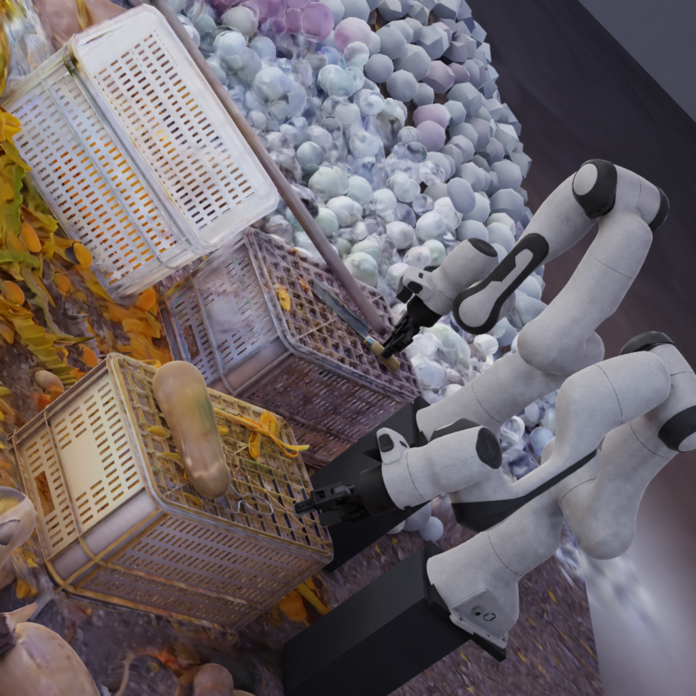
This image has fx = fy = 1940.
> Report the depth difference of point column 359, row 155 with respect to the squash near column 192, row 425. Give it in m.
1.89 m.
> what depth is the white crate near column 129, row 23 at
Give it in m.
4.21 m.
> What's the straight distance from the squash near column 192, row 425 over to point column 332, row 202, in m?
1.77 m.
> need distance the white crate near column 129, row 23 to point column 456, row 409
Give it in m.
1.11 m.
